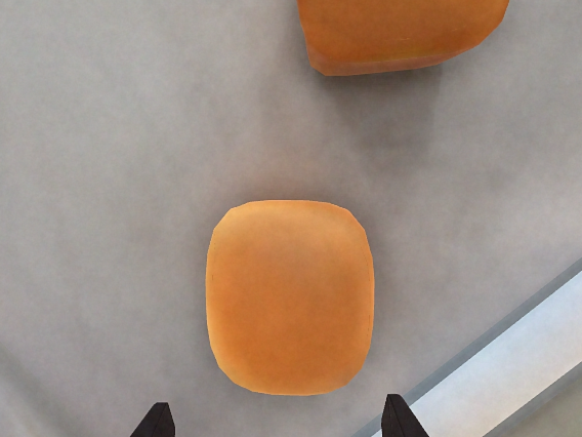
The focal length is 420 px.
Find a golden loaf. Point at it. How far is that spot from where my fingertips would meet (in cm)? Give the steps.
Where the fingertips would meet: pixel (277, 410), depth ≈ 11.3 cm
Golden loaf: pixel (302, 343), depth ≈ 11.2 cm
Ahead = object depth - fingertip depth = 11.2 - 11.3 = -0.1 cm
Right of the fingertips ≈ 0.7 cm
Down from the fingertips ≈ -1.8 cm
Total distance = √(ahead² + right² + down²) = √((-0.1)² + 0.7² + (-1.8)²) = 1.9 cm
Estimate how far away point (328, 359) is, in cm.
11.4
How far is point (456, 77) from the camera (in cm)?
15.1
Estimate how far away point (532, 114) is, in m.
0.15
